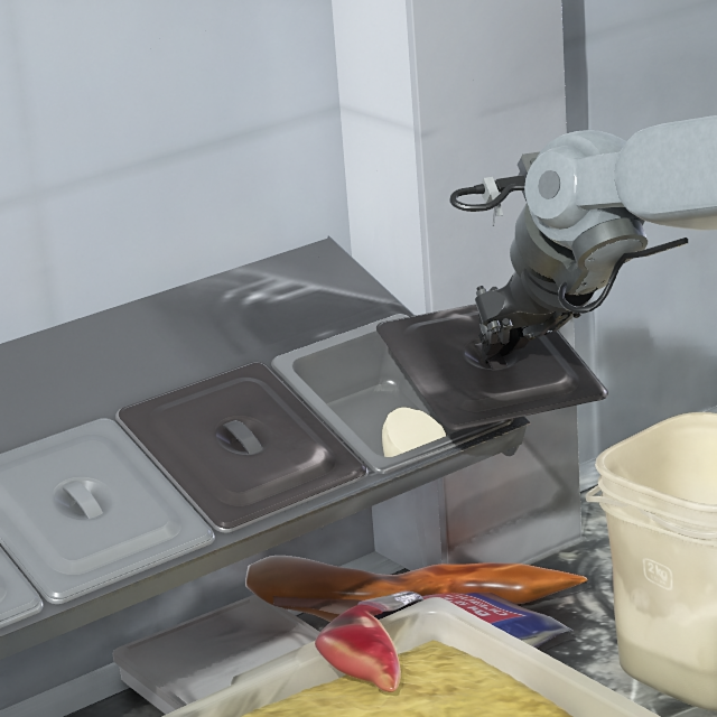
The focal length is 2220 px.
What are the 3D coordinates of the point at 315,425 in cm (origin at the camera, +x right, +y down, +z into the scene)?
(-3.8, 5.9, 196.6)

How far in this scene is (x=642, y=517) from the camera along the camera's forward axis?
6.521 ft

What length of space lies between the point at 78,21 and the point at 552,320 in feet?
1.627

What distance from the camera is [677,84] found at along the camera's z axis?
2.447 meters

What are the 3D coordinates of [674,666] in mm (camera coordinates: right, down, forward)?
(289, 281, 2026)

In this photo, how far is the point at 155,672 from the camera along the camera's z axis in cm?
210.4

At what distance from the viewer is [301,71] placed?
212.9 centimetres

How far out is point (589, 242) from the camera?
5.575 feet

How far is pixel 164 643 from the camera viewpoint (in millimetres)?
2153

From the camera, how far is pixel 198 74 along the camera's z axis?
2058mm

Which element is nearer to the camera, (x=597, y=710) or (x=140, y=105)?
(x=597, y=710)

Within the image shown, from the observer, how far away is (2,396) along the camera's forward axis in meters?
1.947

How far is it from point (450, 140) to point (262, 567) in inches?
18.40

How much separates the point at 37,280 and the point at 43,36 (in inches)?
8.74

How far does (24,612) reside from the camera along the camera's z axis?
1.747 metres

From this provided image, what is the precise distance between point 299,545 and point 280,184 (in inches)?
15.29

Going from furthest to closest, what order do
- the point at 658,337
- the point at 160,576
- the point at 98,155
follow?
the point at 658,337
the point at 98,155
the point at 160,576

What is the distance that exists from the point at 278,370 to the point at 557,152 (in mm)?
426

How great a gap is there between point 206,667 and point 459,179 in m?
0.521

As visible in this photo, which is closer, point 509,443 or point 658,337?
point 509,443

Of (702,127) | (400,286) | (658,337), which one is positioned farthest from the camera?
(658,337)

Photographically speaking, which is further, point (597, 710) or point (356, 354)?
point (356, 354)

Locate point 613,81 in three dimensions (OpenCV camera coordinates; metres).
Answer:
(0.274, -0.298, 2.386)
